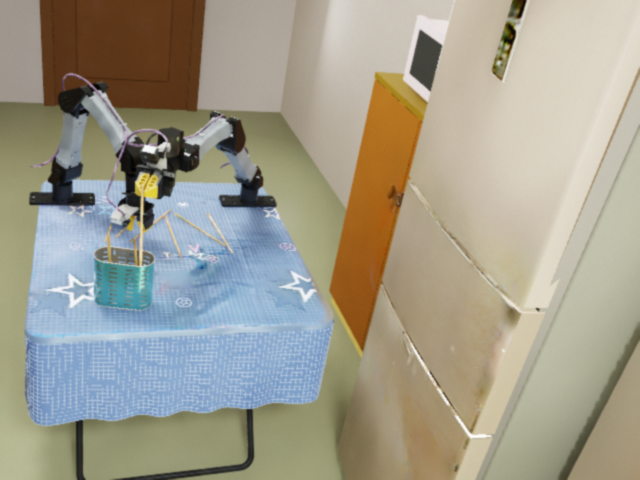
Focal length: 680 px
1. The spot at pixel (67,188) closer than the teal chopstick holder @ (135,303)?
No
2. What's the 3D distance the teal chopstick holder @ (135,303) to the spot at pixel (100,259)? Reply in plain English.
~0.15 m
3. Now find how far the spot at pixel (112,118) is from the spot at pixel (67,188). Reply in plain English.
0.36 m
